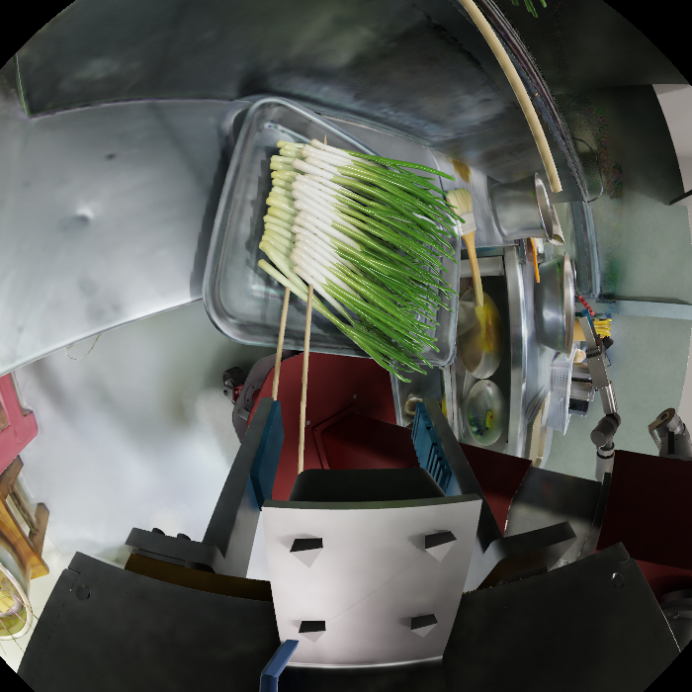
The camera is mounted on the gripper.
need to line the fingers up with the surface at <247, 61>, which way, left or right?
left
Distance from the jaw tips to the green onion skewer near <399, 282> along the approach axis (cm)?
13.2
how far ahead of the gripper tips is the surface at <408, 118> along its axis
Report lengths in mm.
224
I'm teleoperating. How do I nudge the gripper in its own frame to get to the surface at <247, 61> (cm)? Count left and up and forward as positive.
[6.5, 20.9, 8.7]
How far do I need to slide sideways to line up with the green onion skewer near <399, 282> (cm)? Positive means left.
-4.5
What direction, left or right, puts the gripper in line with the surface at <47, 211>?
left
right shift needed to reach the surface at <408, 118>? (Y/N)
Y
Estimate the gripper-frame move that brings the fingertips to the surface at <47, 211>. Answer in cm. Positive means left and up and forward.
[17.9, 11.9, 2.3]
